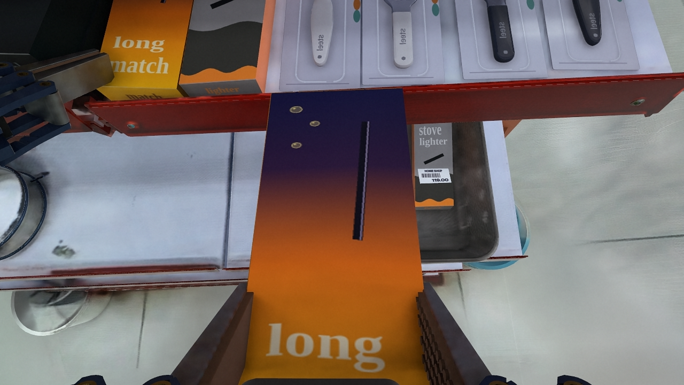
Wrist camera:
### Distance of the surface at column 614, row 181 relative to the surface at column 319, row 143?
143.1cm

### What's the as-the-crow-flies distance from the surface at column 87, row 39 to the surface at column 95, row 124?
7.0cm

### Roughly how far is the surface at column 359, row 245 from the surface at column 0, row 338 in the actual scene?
162.7cm

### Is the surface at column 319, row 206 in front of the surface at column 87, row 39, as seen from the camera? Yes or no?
yes

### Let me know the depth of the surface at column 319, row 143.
17.2cm

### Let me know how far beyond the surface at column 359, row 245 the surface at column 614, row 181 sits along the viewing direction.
106.8cm

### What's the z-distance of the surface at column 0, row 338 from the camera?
116.6cm

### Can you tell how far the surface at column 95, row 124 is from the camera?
30.3cm

